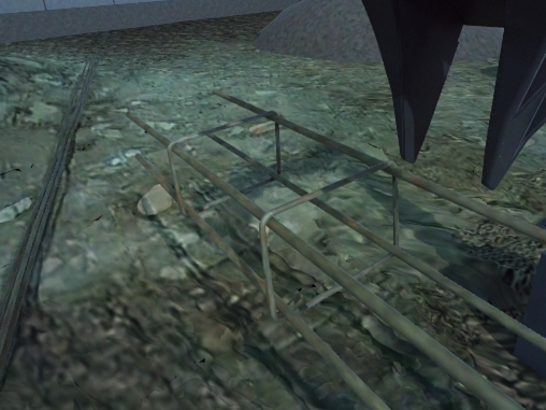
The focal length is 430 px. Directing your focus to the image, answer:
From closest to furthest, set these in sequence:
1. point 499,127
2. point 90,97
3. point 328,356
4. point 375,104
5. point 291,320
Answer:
point 499,127, point 328,356, point 291,320, point 375,104, point 90,97

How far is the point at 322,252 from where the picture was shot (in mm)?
756

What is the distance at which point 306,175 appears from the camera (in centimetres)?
100.5

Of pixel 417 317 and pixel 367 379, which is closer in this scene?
pixel 367 379

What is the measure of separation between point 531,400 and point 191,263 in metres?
0.514

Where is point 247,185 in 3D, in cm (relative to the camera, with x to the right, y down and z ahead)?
(-5.8, -4.6, 98.3)

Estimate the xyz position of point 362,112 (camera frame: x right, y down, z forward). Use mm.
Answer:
(303, -315, 1440)

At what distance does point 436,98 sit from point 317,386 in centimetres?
35.5

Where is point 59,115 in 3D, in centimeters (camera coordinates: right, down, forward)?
(-78.7, -33.0, 155.3)

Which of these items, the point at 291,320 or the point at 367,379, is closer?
the point at 291,320

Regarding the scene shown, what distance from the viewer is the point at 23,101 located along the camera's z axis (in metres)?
1.734

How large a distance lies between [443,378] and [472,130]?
0.967 m

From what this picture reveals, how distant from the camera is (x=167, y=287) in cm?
68.3

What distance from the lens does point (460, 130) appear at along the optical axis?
1254 millimetres

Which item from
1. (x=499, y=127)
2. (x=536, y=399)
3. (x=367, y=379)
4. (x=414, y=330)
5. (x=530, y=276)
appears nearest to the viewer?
(x=499, y=127)

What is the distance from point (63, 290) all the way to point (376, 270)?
0.515 meters

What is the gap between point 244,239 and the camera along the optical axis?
857 mm

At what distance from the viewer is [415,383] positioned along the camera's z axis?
467 mm

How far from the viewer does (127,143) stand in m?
1.285

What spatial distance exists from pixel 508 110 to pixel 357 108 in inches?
53.66

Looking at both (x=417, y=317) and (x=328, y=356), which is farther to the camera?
(x=417, y=317)

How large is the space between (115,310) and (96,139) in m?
0.838

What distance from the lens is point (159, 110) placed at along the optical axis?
1.570 metres
